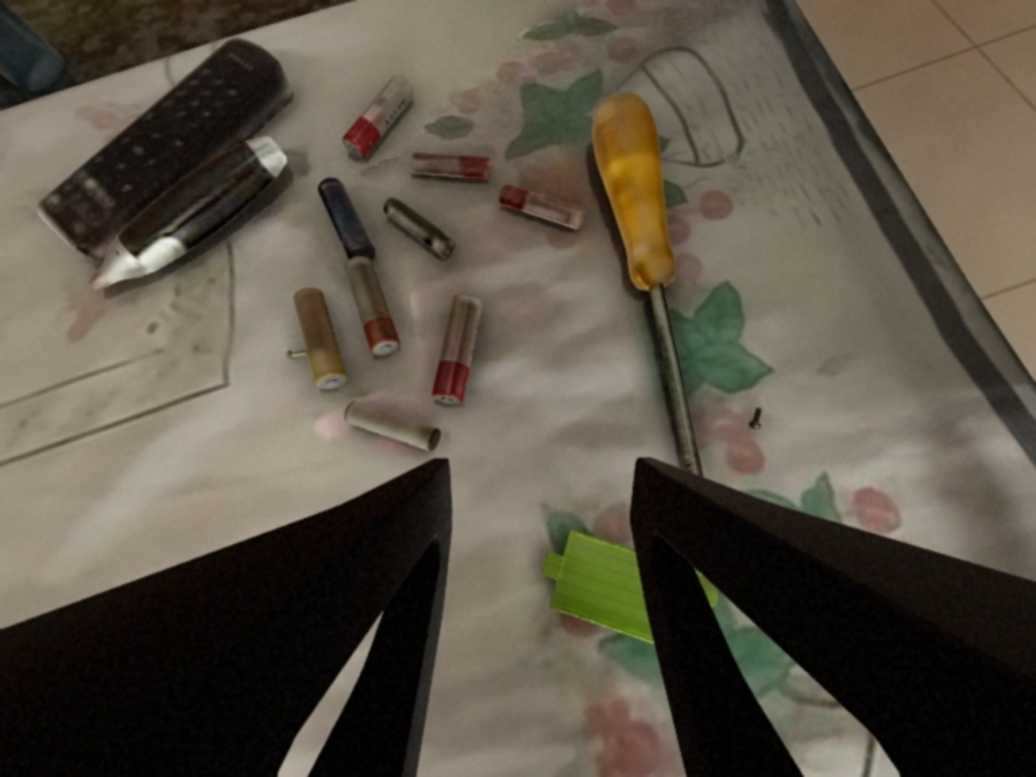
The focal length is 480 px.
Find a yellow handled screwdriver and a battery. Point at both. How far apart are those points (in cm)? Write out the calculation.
Yellow handled screwdriver: at (622, 158), depth ≈ 21.8 cm
Battery: at (332, 363), depth ≈ 21.8 cm
Difference across the image ≈ 16.0 cm
Depth difference = 21.8 − 21.8 = 0.0 cm
Distance = √(difference across the image² + depth difference²) = √(16.0² + 0.0²) = 16.0 cm
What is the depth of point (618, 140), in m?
0.219
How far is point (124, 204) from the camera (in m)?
0.254
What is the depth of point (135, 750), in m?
0.019
